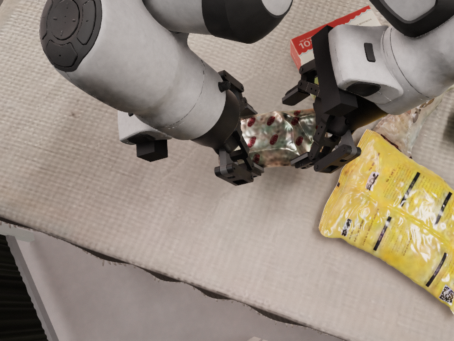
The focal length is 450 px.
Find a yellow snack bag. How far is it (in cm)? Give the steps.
Location: (427, 211)
Opposite edges: (389, 264), (440, 176)
Apparent span = sqrt((440 - 389)**2 + (264 - 176)**2) = 102 px
Physical span ~ 15.4 cm
Distance from the camera = focal length * physical span / apparent span = 450 * 15.4 / 102 = 67.9 cm
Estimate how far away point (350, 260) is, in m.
0.685
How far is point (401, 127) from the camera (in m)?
0.713
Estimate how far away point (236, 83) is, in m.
0.599
